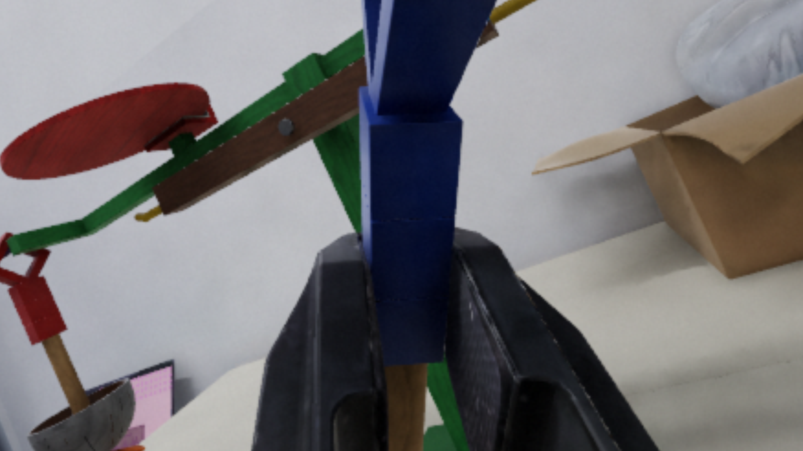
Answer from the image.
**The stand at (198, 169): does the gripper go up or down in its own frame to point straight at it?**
Down

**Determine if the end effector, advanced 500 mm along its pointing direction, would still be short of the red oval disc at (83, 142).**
Nope

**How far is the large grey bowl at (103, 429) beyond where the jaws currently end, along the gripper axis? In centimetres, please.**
15.5 cm

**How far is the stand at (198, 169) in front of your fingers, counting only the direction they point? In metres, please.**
0.170 m

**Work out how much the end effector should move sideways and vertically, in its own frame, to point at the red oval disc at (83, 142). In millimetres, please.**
Left 166 mm and down 42 mm

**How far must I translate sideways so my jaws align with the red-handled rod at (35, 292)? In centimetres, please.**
Left 25.6 cm

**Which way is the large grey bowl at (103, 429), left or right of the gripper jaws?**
Left

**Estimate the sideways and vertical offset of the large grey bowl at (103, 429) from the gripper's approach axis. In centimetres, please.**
Left 19.2 cm and down 26.1 cm

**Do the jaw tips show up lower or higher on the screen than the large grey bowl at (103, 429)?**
Higher

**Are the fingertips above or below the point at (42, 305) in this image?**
Above

